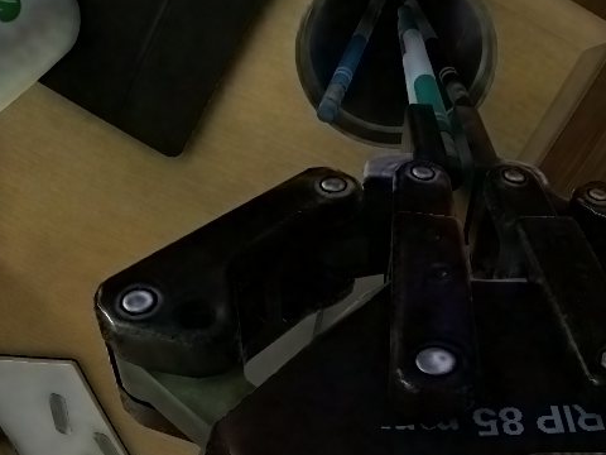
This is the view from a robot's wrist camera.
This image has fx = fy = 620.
the camera and the white slab near (33, 401) more than 0.33 metres apart?
[A] No [B] Yes
Answer:
[B] Yes
I want to know how far the spot at (153, 206) is from the camera.
[A] 1.113 metres [B] 0.517 metres [C] 2.395 metres [D] 5.153 metres
Answer:
[B] 0.517 metres
Find out if the spot at (15, 95) is farther than 0.15 metres from the camera
[A] No [B] Yes
Answer:
[B] Yes
